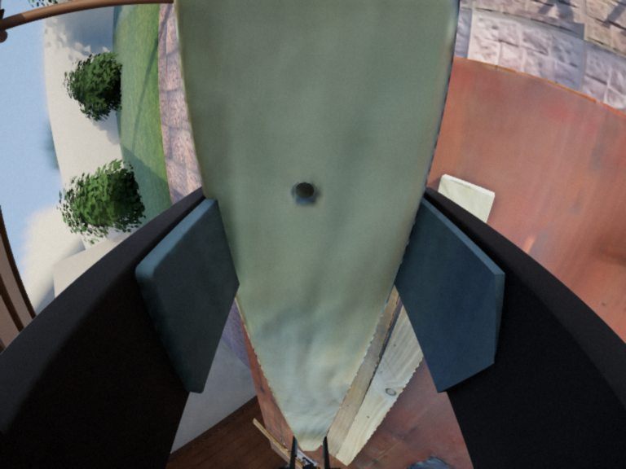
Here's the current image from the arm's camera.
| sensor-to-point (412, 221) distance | 6 centimetres. |
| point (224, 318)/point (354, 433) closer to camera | Point (224, 318). |
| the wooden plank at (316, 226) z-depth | 6 centimetres. |
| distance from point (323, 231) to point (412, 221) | 2 centimetres. |
